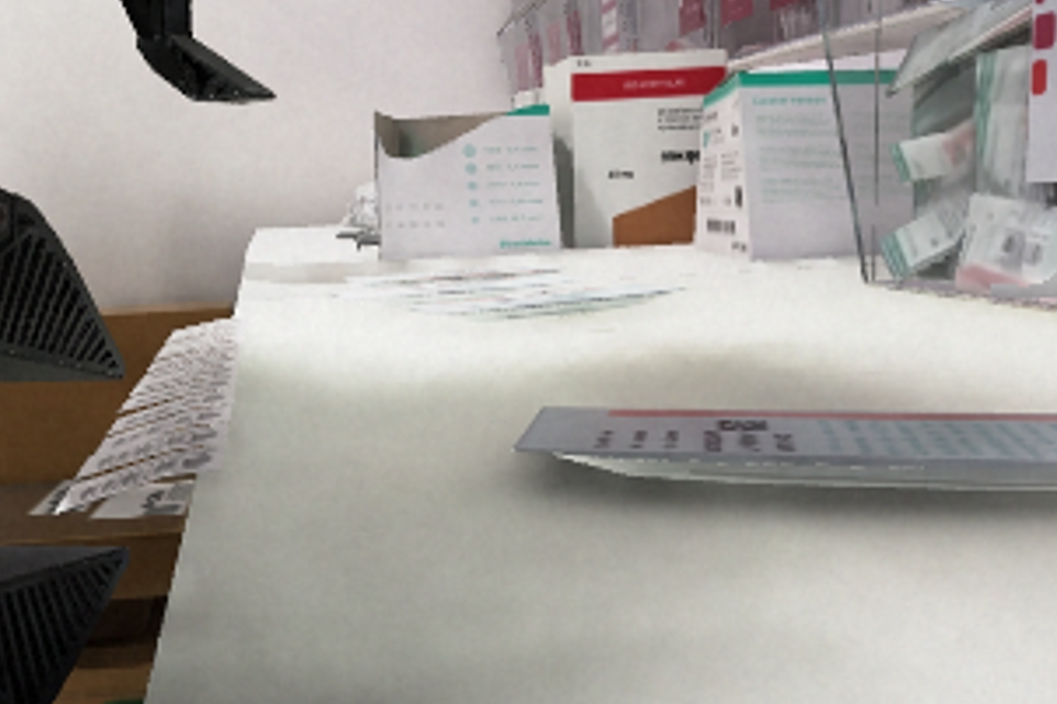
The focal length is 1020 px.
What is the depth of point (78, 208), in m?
1.724
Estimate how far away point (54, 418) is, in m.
1.621
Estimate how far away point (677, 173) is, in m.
0.874
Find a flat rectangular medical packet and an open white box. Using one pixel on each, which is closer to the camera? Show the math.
Flat rectangular medical packet: pixel (817, 436), depth: about 18.9 cm
Open white box: pixel (453, 183), depth: about 81.6 cm
Comparison: 18.9 < 81.6
Closer: flat rectangular medical packet
